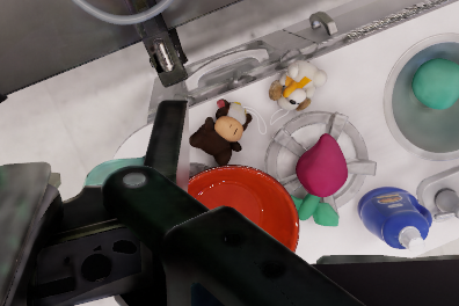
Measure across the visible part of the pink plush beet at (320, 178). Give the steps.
Actual span ≈ 5.8 cm
Edges: (295, 174), (344, 183)
Apparent span = √((344 - 295)² + (183 - 174)²) = 50 px
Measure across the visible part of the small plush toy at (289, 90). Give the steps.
Actual span ≈ 4.7 cm
Edges: (278, 80), (307, 106)
Apparent span = √((307 - 278)² + (106 - 80)²) = 39 px
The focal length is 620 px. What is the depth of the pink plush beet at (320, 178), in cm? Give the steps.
Depth = focal length · actual span / apparent span = 620 · 5.8 / 50 = 71.9 cm
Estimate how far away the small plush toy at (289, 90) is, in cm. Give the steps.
Depth = focal length · actual span / apparent span = 620 · 4.7 / 39 = 74.7 cm
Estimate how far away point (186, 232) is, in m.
0.095
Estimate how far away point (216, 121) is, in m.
0.724
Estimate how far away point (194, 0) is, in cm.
42.2
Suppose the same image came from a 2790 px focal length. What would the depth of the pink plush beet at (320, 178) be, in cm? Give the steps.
Depth = focal length · actual span / apparent span = 2790 · 5.8 / 50 = 323.6 cm
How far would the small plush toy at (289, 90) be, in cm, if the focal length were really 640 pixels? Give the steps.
Depth = focal length · actual span / apparent span = 640 · 4.7 / 39 = 77.1 cm
